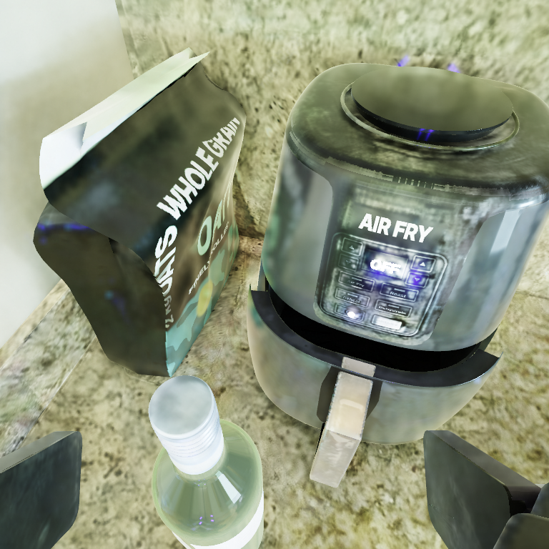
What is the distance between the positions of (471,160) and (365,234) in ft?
0.295

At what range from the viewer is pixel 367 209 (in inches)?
11.26

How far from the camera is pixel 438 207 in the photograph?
0.270 meters

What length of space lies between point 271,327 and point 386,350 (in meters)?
0.198

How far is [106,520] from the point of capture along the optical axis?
1.344 ft

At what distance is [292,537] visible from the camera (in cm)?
40.2

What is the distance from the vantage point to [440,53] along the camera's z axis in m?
0.422

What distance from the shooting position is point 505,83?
0.381 meters

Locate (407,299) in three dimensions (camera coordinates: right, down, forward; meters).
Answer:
(0.108, 0.020, 0.317)

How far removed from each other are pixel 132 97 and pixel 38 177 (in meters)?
0.159

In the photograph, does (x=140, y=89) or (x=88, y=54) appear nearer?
(x=140, y=89)

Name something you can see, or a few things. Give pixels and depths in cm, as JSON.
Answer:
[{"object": "black pouch", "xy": [138, 272], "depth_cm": 40.4}, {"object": "glass bottle", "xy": [212, 489], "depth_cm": 22.6}, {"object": "air fryer", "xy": [379, 159], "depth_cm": 28.2}]

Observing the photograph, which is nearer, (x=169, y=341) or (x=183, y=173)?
(x=183, y=173)

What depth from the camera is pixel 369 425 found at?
16.16 inches

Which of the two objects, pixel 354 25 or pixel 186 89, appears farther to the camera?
pixel 186 89

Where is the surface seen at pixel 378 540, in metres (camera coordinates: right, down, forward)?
(0.107, 0.274, 0.402)

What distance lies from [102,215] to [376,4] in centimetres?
35.0

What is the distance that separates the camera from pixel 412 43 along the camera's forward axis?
42.3 centimetres
